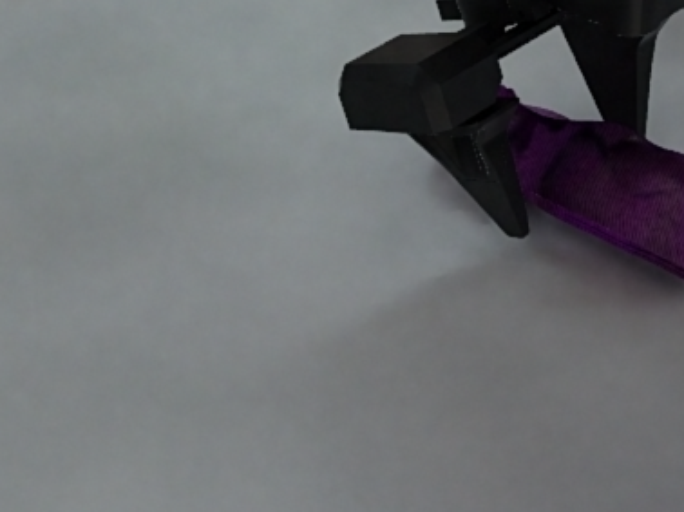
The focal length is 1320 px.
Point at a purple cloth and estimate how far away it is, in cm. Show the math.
Pixel: (643, 190)
Edges: (592, 235), (640, 135)
Apparent size = sqrt((640 - 592)**2 + (235 - 135)**2) = 111 px
Actual size ~ 4.9 cm
Distance = focal length * actual size / apparent size = 1320 * 4.9 / 111 = 58.3 cm
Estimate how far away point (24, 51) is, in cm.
75.6
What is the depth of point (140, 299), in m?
0.571
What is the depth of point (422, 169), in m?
0.640
